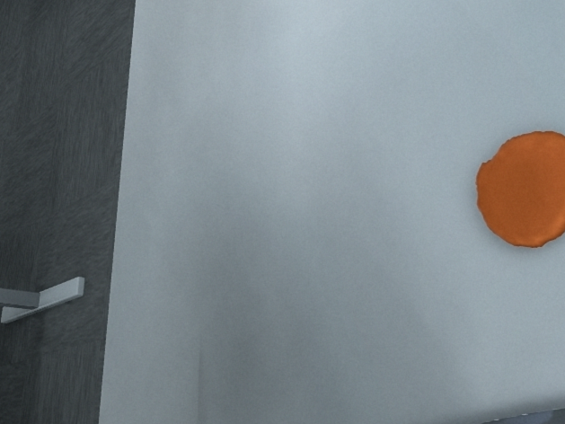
Question: distance camera pixel (286, 402)
(in centimeters) Answer in a sentence.
Answer: It's 33.0cm away.

Question: How do pixel (547, 295) and pixel (207, 251) compare, which is closer to the camera? Tell me briefly.
Answer: Pixel (547, 295).

Question: I'm trying to figure out if pixel (444, 314) or pixel (304, 246) is closer to the camera. Which? Answer in a sentence.
Answer: Pixel (444, 314) is closest.

